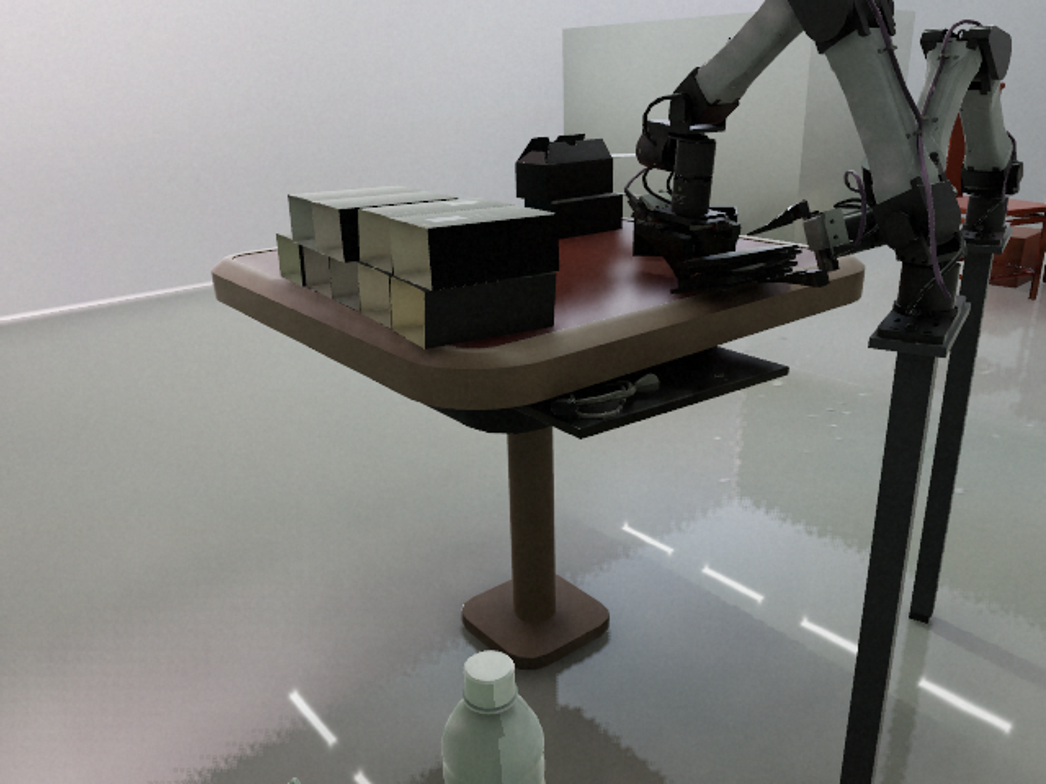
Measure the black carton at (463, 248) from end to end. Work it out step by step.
Real size ≈ 20.8 cm
Opposite edges: (392, 255), (558, 239)
Apparent size = sqrt((558 - 392)^2 + (255 - 239)^2) = 167 px
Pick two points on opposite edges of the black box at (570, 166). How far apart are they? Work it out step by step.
Real size ≈ 20.4 cm
Opposite edges: (514, 172), (612, 163)
Apparent size = sqrt((612 - 514)^2 + (172 - 163)^2) = 98 px
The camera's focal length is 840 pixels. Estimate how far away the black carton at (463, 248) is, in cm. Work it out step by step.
Depth = focal length * real size / apparent size = 840 * 20.8 / 167 = 104.6 cm
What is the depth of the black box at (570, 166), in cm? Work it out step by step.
Depth = focal length * real size / apparent size = 840 * 20.4 / 98 = 174.9 cm
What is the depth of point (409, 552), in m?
2.068
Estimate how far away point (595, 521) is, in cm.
218.7
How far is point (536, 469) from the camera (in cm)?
161.4
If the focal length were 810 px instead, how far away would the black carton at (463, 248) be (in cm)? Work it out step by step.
Depth = focal length * real size / apparent size = 810 * 20.8 / 167 = 100.9 cm
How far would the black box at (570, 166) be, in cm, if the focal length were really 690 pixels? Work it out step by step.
Depth = focal length * real size / apparent size = 690 * 20.4 / 98 = 143.6 cm
